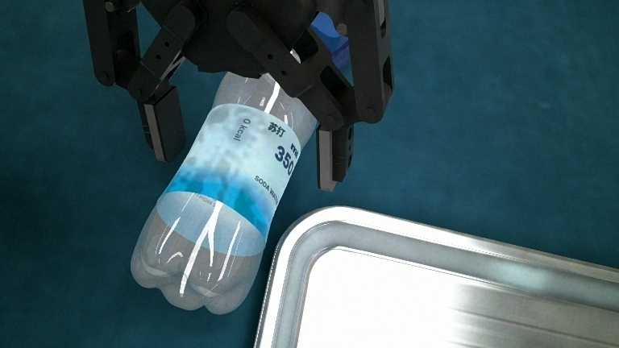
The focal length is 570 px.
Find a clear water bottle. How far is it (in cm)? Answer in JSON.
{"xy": [217, 238], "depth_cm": 25.7}
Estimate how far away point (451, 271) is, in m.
0.331
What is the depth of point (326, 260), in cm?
32.3
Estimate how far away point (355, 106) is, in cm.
25.7
